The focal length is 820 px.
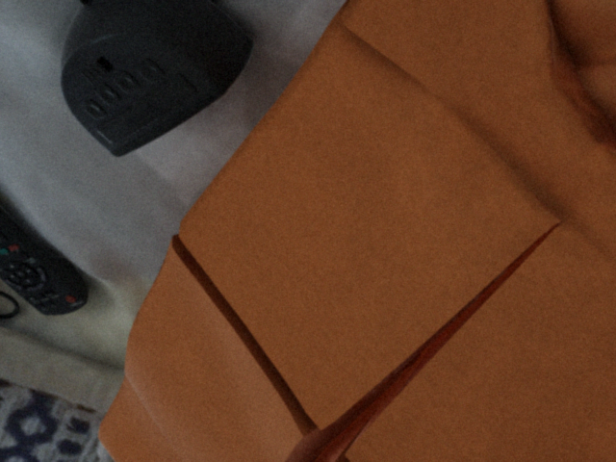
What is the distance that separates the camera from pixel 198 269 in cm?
40.9

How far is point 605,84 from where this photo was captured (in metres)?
0.299

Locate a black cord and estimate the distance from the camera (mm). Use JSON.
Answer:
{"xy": [15, 313], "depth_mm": 705}

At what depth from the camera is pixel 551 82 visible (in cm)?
29.6

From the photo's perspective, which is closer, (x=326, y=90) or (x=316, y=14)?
(x=326, y=90)

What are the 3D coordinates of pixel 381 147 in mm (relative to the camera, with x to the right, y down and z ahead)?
(30, -34, 334)

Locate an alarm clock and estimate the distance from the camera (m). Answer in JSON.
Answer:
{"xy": [129, 96], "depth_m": 0.403}

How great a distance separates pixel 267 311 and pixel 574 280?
5.58 inches

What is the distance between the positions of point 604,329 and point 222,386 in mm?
204

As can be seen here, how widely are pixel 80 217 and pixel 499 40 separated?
0.366 metres

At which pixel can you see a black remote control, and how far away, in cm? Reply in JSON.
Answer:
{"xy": [26, 268], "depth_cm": 61.4}

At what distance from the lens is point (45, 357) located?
0.690m

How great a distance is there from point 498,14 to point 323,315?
0.145m

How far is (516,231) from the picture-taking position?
30.0cm

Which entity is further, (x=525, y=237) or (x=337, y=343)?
(x=337, y=343)

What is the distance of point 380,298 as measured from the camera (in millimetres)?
342

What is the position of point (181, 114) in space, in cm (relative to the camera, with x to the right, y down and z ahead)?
(-6.2, -5.7, 40.3)

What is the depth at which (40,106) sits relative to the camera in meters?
0.486

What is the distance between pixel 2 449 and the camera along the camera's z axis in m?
0.667
